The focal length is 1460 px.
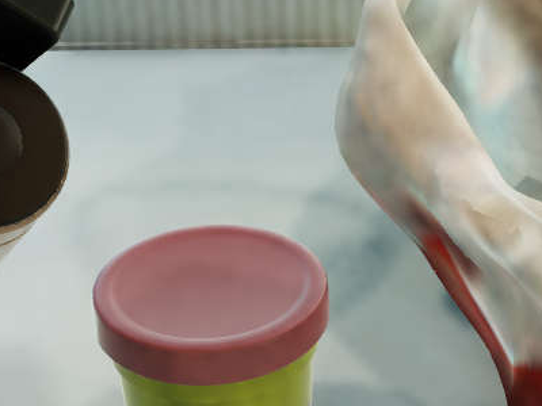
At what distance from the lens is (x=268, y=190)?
0.454 meters

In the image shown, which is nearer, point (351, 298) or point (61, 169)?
point (61, 169)

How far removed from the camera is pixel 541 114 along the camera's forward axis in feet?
1.507

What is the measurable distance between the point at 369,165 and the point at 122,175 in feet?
0.466

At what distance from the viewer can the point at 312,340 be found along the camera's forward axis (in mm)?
297

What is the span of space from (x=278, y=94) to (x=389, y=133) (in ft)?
0.608

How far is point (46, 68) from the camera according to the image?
1.782ft

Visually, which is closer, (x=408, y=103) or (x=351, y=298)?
(x=408, y=103)

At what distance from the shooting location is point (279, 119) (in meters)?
0.497

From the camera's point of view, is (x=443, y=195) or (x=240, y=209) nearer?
(x=443, y=195)

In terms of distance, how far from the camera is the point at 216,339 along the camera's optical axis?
0.945ft

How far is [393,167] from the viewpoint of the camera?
333 mm

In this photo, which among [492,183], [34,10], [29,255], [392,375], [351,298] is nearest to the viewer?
[34,10]

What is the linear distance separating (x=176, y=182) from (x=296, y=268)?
156mm

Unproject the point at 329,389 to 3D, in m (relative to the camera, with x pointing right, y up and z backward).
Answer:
(0.015, -0.047, -0.364)

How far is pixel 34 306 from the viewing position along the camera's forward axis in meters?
0.403

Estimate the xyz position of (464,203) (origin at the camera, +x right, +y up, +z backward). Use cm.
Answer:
(4.2, 0.0, -31.4)

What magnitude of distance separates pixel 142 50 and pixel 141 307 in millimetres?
266

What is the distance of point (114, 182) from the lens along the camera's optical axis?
46.4 centimetres

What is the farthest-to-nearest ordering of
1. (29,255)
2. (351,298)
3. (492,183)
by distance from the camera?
(29,255) > (351,298) > (492,183)

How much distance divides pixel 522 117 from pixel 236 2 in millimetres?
136

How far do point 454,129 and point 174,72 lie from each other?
0.226 m

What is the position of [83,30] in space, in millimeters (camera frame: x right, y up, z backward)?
(-71, 66, -553)
